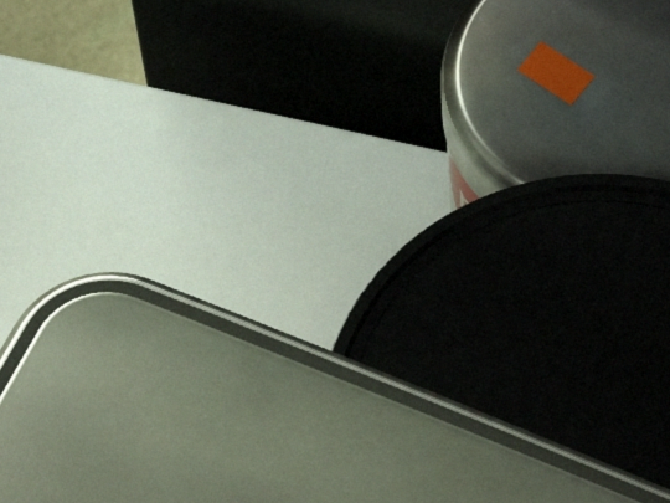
### Please tell me the depth of pixel (432,307) as seen from the camera. Give it in centimetres. Use a full sentence.
In camera coordinates, pixel (432,307) has a depth of 111 cm.

### Out of pixel (424,253) and pixel (647,482), which one is the farther away? Use a full sentence.
Between pixel (424,253) and pixel (647,482), the greater distance from the camera belongs to pixel (424,253).

### Checking: how far is pixel (308,109) from pixel (252,466)? Give it in centimetres. Use a full sentence.
The real-world distance between pixel (308,109) and pixel (252,466) is approximately 50 cm.

### does pixel (27,203) sit further than 83 cm away from the lens
(Y/N)
Y

